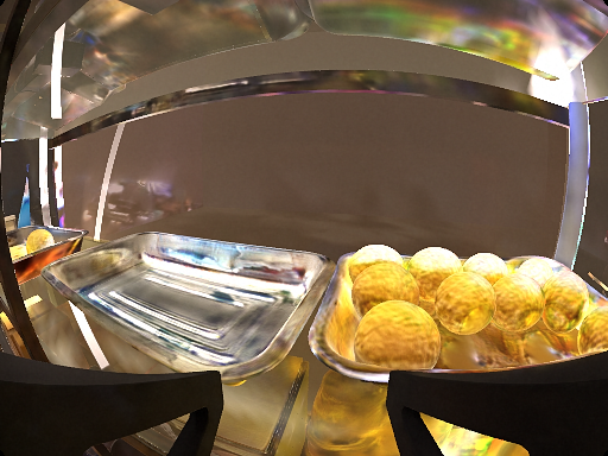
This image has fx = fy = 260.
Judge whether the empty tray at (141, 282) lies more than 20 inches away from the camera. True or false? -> false
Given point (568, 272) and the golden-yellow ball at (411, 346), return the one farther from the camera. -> point (568, 272)
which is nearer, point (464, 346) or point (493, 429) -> point (493, 429)
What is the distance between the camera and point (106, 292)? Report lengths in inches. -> 9.1 inches
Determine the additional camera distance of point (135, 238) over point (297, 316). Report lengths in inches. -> 6.8 inches
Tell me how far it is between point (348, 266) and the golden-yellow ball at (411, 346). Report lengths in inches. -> 5.4 inches
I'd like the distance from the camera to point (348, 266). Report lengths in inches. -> 9.9 inches
